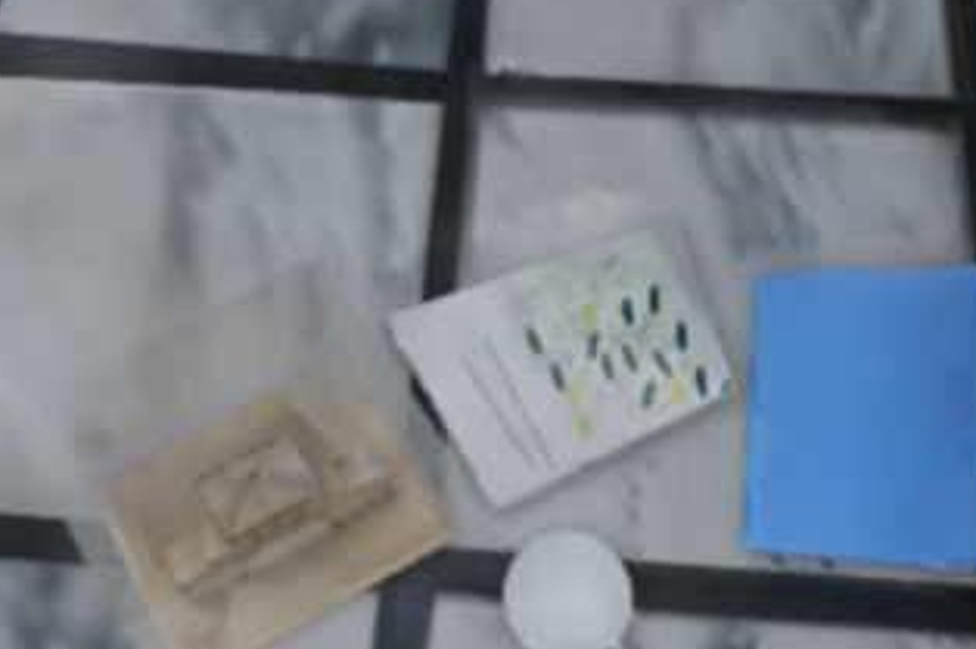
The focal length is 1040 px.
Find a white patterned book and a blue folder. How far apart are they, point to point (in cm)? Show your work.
White patterned book: pixel (511, 383), depth ≈ 102.1 cm
Blue folder: pixel (853, 402), depth ≈ 101.7 cm
Gap across the image ≈ 33.4 cm
Depth gap = 102.1 − 101.7 = 0.4 cm
Straight-line distance = √(gap across the image² + depth gap²) = √(33.4² + 0.4²) = 33.4 cm
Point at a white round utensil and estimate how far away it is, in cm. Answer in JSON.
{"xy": [557, 610], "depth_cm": 95.1}
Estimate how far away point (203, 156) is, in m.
1.155
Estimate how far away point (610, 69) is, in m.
1.194
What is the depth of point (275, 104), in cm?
118.2
